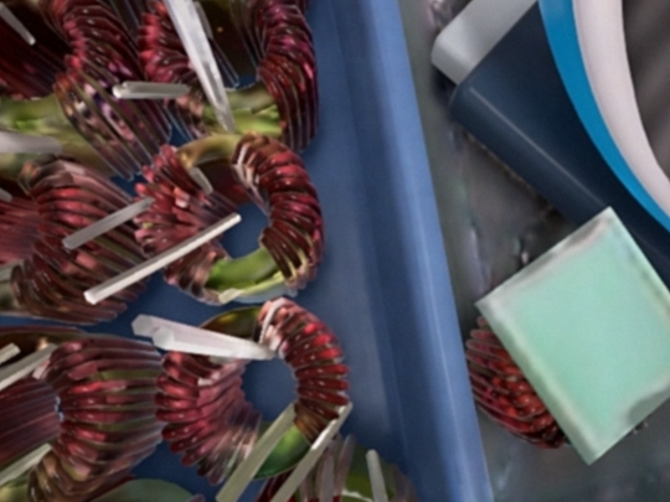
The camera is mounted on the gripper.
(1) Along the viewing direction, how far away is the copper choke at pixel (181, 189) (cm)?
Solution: 10.5 cm, roughly.
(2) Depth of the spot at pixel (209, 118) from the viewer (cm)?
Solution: Roughly 11.3 cm.
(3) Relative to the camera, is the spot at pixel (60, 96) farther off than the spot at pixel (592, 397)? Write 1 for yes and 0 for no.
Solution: 1
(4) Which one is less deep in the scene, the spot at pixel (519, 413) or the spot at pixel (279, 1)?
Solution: It's the spot at pixel (519, 413).
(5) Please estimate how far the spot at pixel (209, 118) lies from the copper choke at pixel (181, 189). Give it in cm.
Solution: About 2.1 cm, straight-line.
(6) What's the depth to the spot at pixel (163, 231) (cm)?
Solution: 10.1 cm or so.
